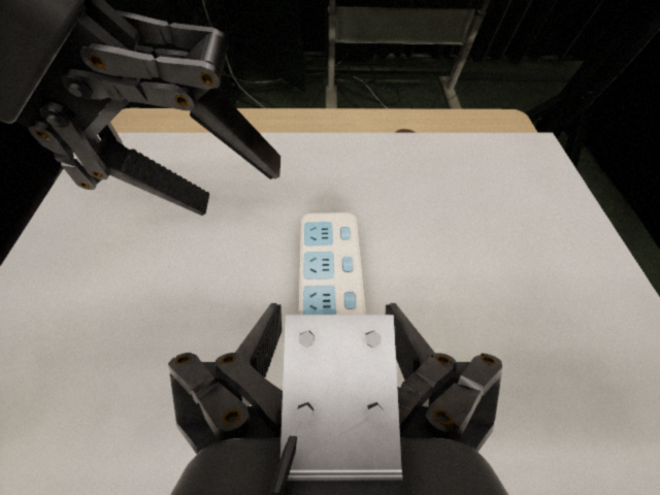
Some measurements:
[request] Tell me how far it is between point (640, 199) and the white power strip located at (330, 241). Measure in mm.
[reply] 1619 mm
[request] What is the true 3D distance from point (288, 134) to point (414, 242)? Measure in mm.
[reply] 276 mm
[request] How far is point (342, 173) from me, looking through this camera? Measure in mm.
[reply] 398 mm
[request] what depth is the white power strip located at (330, 241) at
Measure in mm.
[reply] 306 mm
